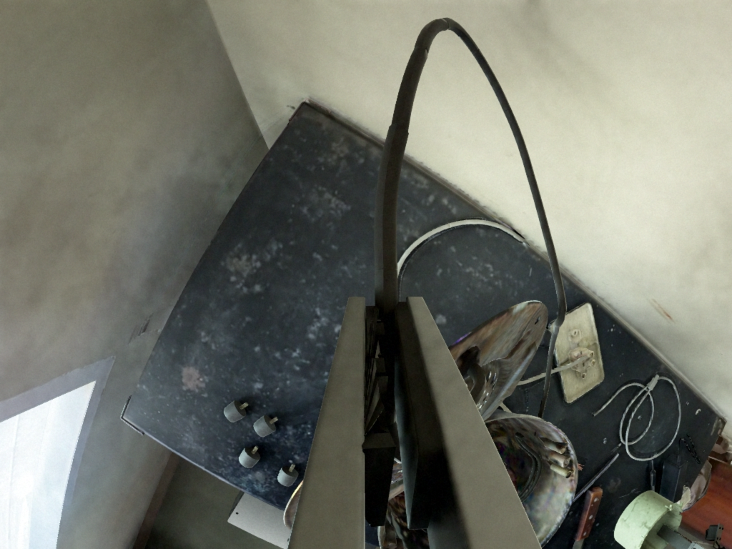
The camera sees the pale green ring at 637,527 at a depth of 332 millimeters.
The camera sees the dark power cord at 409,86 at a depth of 90 millimeters.
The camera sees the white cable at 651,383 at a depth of 426 millimeters.
